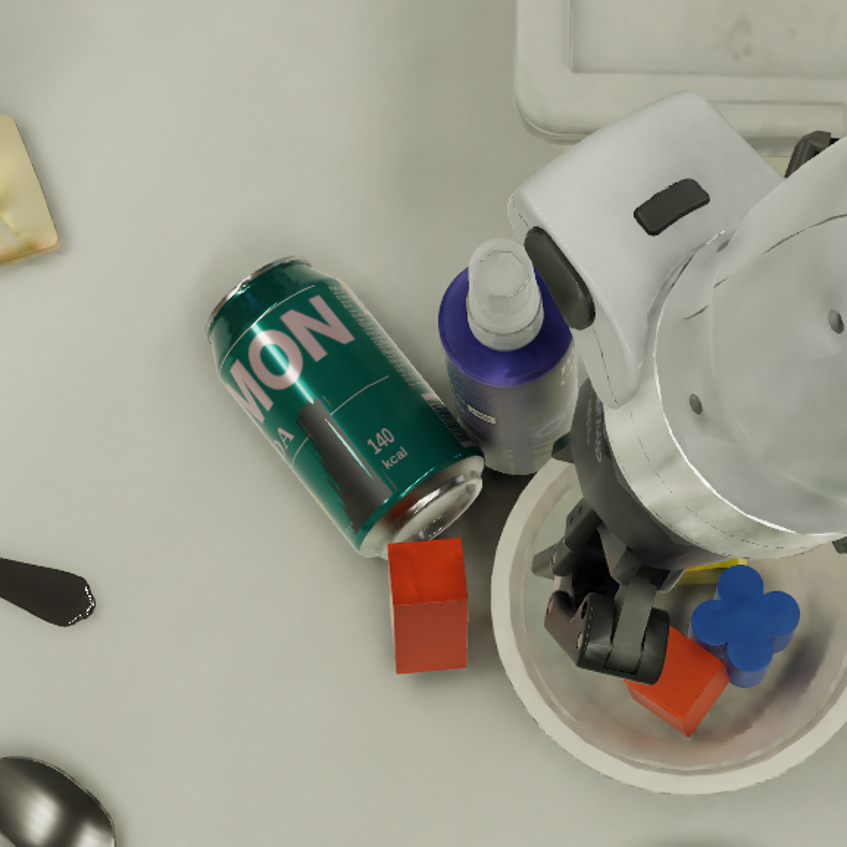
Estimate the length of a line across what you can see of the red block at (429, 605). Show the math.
Physical size: about 2.9 cm
Edges: (391, 609), (467, 602)
Size in the image = sqrt((467 - 391)^2 + (609 - 602)^2) = 76 px
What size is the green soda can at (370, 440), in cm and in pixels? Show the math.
Physical size: about 13.1 cm
Edges: (242, 280), (442, 530)
Size in the image = sqrt((442 - 242)^2 + (530 - 280)^2) = 320 px
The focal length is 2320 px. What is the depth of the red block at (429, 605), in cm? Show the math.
Depth = focal length * physical size / size in the image = 2320 * 2.9 / 76 = 88.5 cm
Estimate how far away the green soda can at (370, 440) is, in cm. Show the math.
Depth = focal length * physical size / size in the image = 2320 * 13.1 / 320 = 95.0 cm
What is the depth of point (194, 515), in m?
0.973
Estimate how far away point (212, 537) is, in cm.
97.0
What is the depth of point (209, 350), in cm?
99.2
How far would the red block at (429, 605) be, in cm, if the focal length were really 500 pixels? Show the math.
Depth = focal length * physical size / size in the image = 500 * 2.9 / 76 = 19.1 cm
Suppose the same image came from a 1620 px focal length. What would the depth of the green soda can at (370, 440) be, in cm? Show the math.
Depth = focal length * physical size / size in the image = 1620 * 13.1 / 320 = 66.3 cm
